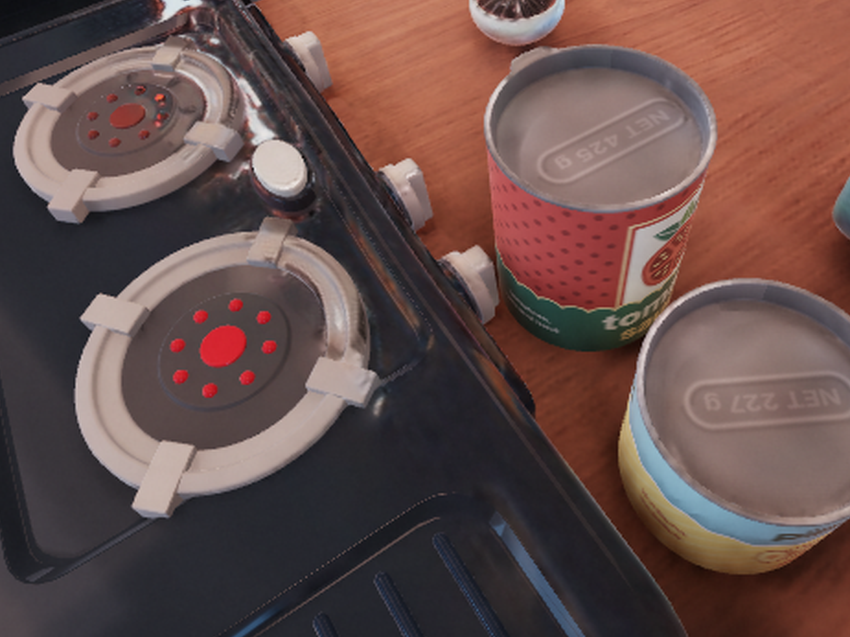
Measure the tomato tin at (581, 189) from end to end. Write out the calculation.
True size ≈ 10.0 cm
Edge pixels: (538, 338), (624, 47)
Size in the image = √((624 − 538)² + (338 − 47)²) = 303 px
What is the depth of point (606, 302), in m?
0.22
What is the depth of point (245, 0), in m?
0.71
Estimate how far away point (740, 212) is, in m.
0.28
